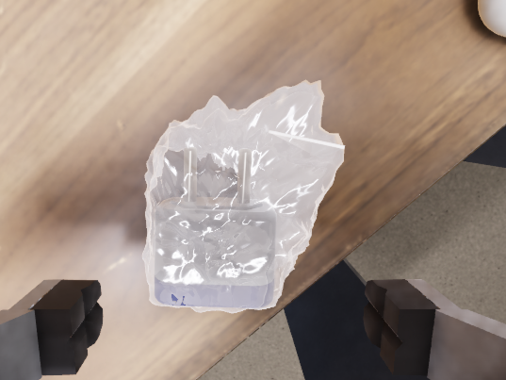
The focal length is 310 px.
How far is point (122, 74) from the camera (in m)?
0.114
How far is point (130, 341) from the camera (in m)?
0.133
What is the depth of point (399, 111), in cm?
11.6
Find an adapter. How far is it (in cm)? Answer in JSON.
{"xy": [251, 236], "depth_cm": 9.9}
